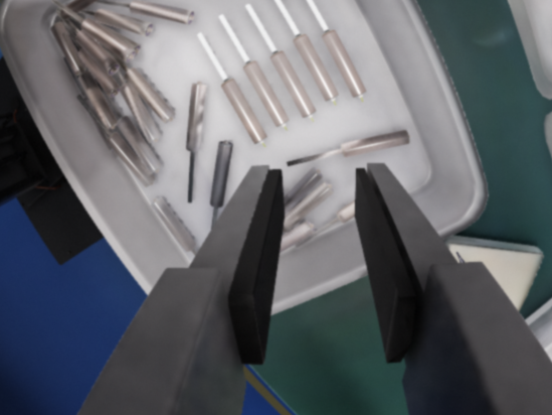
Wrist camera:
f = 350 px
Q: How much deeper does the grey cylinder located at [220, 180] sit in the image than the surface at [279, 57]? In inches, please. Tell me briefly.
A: About 1.3 in.
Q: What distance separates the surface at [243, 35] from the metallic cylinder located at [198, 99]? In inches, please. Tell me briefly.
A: About 2.1 in apart.
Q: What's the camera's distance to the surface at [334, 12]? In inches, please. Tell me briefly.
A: Its depth is about 8.2 in.
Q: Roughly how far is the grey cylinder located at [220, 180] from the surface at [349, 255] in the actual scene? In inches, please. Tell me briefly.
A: Around 4.1 in.
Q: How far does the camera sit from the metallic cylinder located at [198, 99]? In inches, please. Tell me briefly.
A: Estimated at 8.9 in.
